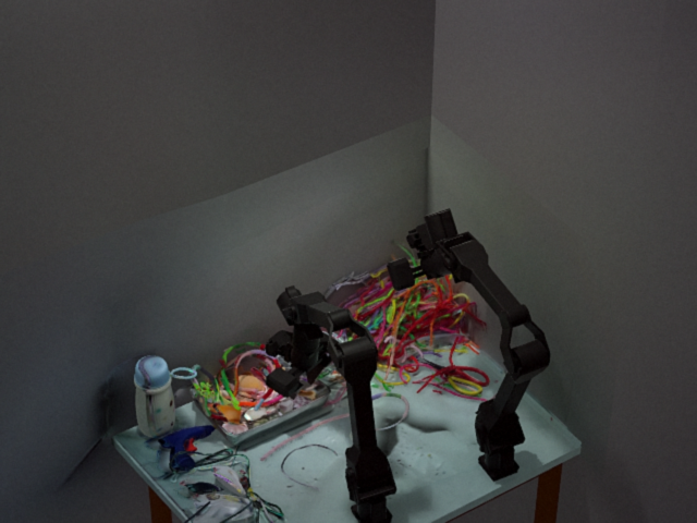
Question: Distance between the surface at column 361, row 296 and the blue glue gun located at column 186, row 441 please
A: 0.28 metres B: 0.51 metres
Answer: B: 0.51 metres

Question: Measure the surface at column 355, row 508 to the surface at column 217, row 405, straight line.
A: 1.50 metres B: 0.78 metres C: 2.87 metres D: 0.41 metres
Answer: D: 0.41 metres

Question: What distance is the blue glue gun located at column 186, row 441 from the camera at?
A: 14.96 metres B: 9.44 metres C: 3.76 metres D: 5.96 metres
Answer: C: 3.76 metres

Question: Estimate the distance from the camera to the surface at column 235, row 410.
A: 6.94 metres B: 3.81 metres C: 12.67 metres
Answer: B: 3.81 metres

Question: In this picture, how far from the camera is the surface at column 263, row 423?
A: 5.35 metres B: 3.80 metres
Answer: B: 3.80 metres

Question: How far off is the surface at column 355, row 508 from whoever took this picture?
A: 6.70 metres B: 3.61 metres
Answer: B: 3.61 metres

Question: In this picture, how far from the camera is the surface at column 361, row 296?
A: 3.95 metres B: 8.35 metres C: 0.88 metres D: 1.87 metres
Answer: A: 3.95 metres

